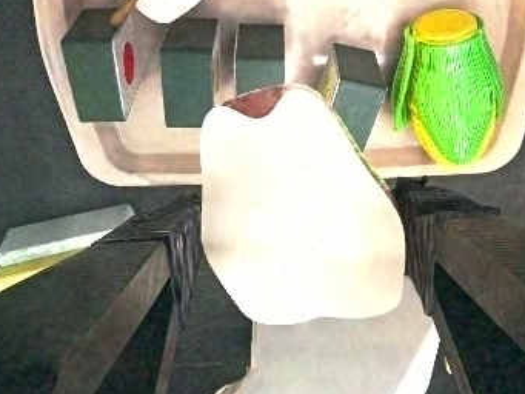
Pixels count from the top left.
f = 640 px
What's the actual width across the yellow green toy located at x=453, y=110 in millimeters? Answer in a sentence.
The yellow green toy located at x=453, y=110 is roughly 33 millimeters across.
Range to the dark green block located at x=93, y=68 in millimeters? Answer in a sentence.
The depth at the dark green block located at x=93, y=68 is 254 millimeters.
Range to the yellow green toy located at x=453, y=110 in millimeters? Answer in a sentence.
The yellow green toy located at x=453, y=110 has a depth from the camera of 264 millimeters.
